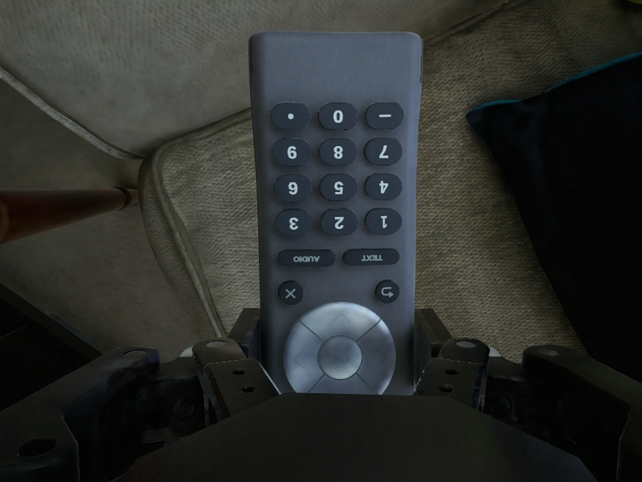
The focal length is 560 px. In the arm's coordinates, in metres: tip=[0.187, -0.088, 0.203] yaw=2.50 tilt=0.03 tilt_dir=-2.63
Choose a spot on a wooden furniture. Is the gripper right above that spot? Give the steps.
Wooden furniture: pixel (10, 209)
Going straight down, the gripper lands at: (326, 239)
Error right in the image: about -0.272 m
Error up in the image: about 0.019 m
Image right, in the arm's axes = (cos(yaw), sin(yaw)) = (cos(2.50), sin(2.50)) = (-0.801, 0.598)
Image up, in the arm's axes = (-sin(yaw), cos(yaw)) = (-0.598, -0.801)
Move = error right * image right + error up * image up = -0.272 * (-0.801, 0.598) + 0.019 * (-0.598, -0.801) = (0.207, -0.178) m
Target = tip + move = (0.187, -0.088) + (0.207, -0.178) = (0.394, -0.266) m
Length of the move = sqrt(0.207^2 + (-0.178)^2) = 0.273 m
Lined up (within 0.02 m)? 0.273 >= 0.02, so no
